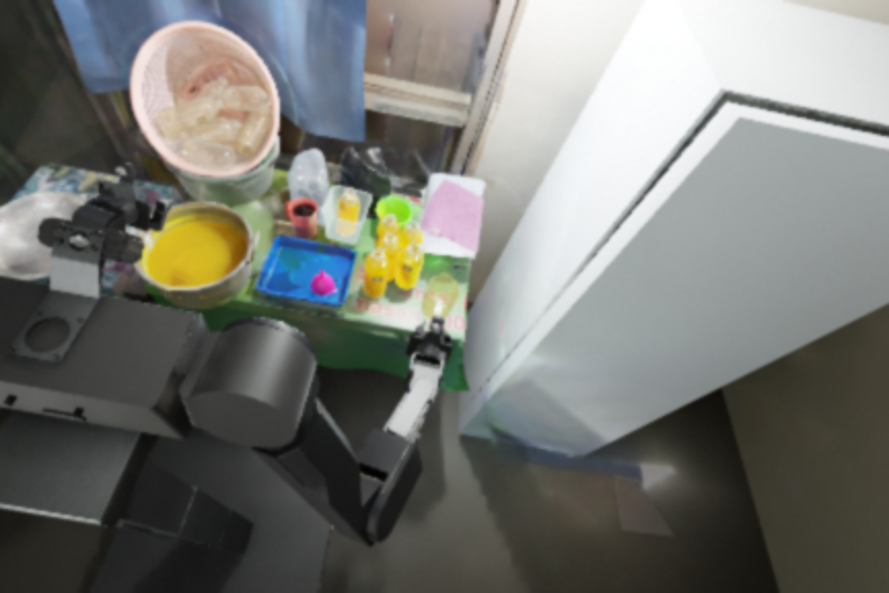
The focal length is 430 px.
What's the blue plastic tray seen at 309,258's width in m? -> 0.24 m
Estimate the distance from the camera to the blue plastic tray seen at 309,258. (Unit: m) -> 1.24 m
